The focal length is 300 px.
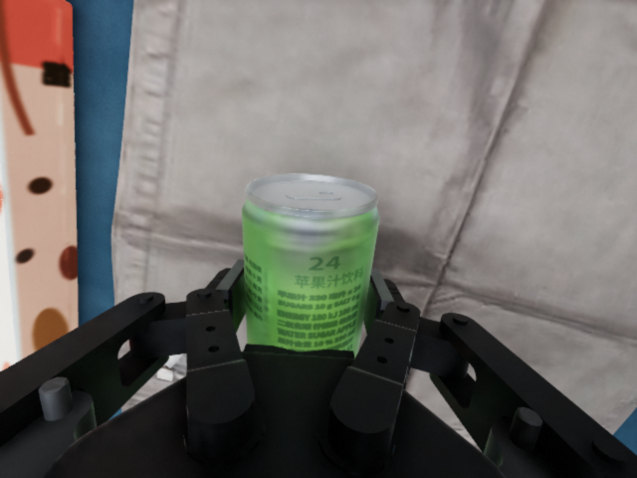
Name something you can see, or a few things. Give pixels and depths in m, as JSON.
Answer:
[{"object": "green drink can", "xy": [318, 278], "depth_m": 0.109}]

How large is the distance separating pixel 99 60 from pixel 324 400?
0.726 feet

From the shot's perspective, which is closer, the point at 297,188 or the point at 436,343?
the point at 436,343

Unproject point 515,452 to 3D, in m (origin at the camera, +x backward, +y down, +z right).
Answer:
(-0.066, 0.047, 0.043)

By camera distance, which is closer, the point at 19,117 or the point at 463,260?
the point at 19,117

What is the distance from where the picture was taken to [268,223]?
10.5 cm

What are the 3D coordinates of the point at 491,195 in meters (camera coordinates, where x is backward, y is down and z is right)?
(-0.195, -0.028, 0.111)

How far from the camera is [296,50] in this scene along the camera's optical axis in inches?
6.82

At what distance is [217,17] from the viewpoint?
0.169m

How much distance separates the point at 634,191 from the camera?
0.194 meters

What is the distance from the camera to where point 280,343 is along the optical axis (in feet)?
0.403

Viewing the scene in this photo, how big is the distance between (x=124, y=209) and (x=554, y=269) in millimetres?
292

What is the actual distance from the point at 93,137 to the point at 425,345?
22.1cm

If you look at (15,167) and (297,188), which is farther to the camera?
(15,167)

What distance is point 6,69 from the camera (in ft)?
0.467

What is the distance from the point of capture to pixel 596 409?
0.789 feet

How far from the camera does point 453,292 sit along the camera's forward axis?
0.696ft

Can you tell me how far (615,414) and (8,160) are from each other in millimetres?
440
